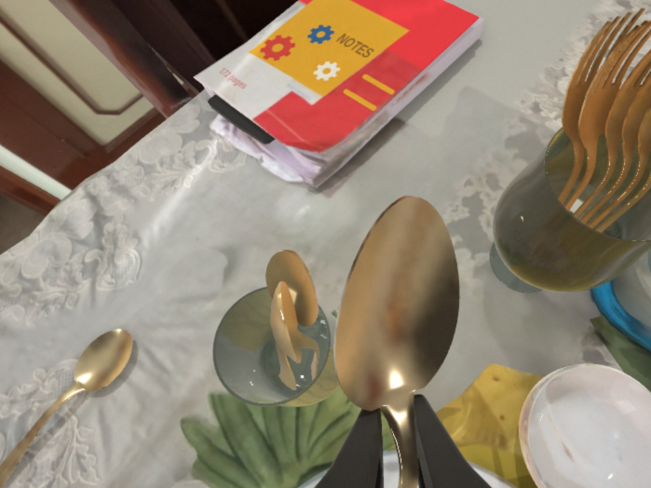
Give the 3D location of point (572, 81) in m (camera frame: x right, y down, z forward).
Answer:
(0.120, -0.079, 0.161)

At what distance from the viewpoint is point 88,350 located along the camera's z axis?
0.322 metres

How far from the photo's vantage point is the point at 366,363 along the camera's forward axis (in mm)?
90

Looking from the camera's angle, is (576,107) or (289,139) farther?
(289,139)

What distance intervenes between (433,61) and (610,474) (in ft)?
1.268

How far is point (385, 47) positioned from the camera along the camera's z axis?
366mm

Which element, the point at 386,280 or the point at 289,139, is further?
the point at 289,139

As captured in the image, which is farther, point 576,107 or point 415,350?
point 576,107

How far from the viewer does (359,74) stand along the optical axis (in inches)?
14.08

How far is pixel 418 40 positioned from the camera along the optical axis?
363 mm

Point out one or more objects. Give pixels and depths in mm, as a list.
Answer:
- gold spoon (397, 303): 89 mm
- small white bowl (593, 410): 244 mm

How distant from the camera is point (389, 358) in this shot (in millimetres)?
93

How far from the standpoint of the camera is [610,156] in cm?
18.1

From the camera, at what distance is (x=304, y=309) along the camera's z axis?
0.197 m

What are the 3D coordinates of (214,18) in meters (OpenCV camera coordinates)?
(-0.125, -0.265, 0.454)

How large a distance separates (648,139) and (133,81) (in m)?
0.451

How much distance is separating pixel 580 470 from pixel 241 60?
1.528 feet

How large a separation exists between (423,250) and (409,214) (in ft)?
0.040
